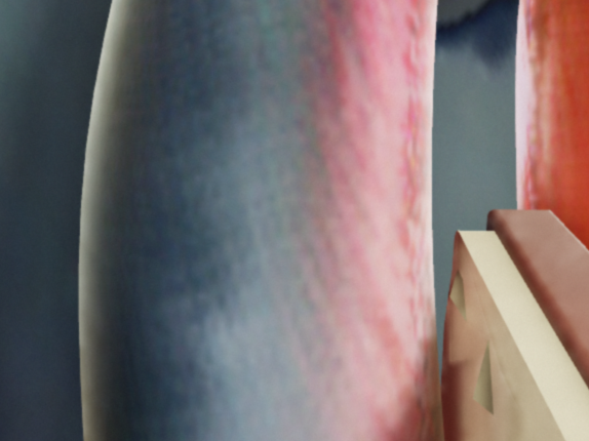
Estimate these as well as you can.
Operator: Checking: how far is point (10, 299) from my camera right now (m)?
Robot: roughly 0.116 m
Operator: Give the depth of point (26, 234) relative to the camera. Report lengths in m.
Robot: roughly 0.117 m
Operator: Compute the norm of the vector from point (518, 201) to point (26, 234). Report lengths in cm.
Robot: roughly 5.1 cm
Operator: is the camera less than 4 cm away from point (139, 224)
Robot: nope
